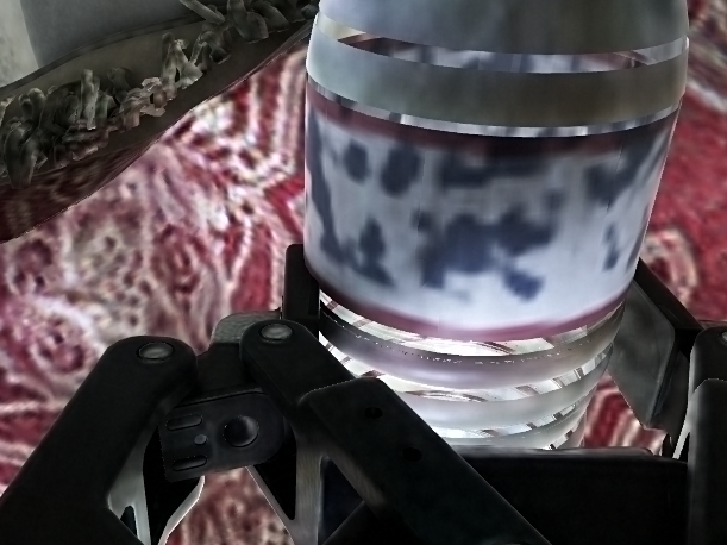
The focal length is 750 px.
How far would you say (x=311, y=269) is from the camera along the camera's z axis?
0.144 metres

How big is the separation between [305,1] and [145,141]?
8.7 cm

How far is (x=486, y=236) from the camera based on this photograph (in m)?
0.119

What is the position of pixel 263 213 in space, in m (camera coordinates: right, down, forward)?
(-0.038, -0.022, 0.286)

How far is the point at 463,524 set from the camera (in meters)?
0.076

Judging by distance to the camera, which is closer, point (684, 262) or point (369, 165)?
point (369, 165)

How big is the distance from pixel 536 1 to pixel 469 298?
46 mm

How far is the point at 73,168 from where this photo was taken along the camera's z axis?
0.301 m

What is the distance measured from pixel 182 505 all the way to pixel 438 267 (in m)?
0.056

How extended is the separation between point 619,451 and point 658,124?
0.054 m

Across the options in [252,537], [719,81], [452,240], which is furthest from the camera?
[252,537]

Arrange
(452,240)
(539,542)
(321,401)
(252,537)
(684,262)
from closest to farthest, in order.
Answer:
(539,542) < (321,401) < (452,240) < (684,262) < (252,537)

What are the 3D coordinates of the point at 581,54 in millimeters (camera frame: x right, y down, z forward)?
(31, -31, 110)

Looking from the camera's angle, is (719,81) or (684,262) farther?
(684,262)

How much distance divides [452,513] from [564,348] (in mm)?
65

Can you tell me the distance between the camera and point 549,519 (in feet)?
0.286

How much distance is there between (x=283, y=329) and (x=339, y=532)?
0.041 metres

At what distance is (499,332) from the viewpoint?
5.04 inches

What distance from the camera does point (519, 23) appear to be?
0.108m

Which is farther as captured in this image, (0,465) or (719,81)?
(0,465)

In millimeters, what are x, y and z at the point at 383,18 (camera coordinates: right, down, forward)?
(3, -37, 114)

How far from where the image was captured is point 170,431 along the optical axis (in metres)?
0.112

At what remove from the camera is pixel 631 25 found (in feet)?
0.369
